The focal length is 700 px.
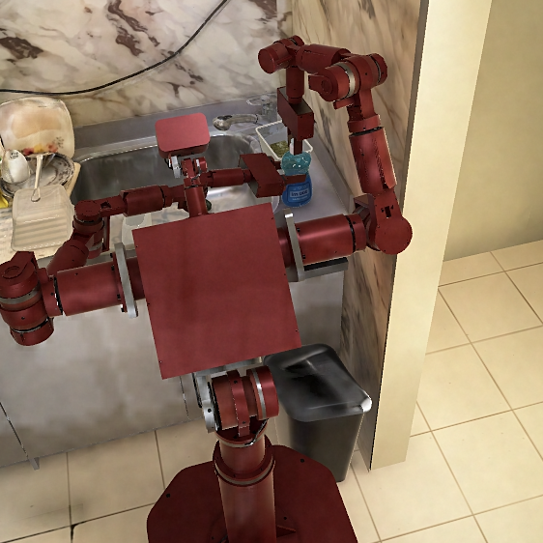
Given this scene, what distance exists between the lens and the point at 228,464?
62.31 inches

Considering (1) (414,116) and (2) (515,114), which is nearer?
(1) (414,116)

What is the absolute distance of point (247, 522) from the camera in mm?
1730

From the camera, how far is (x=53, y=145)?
6.901ft

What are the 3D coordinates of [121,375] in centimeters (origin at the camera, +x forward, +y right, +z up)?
(215.8, -46.4, -31.9)

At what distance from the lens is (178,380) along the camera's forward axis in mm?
2250

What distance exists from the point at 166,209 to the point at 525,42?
134.5cm

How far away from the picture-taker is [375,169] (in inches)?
54.72

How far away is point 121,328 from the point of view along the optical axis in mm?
2012

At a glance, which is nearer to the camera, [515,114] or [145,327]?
[145,327]

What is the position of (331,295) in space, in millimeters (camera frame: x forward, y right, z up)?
(2158, 186, -72)

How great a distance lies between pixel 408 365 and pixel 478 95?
3.494ft

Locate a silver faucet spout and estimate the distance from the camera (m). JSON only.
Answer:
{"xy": [217, 124], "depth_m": 1.988}

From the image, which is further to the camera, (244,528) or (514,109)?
(514,109)

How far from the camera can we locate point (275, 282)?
1.41 meters

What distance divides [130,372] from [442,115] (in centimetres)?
125.8

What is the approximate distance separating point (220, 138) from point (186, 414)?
3.087 ft

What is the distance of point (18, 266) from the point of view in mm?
1360
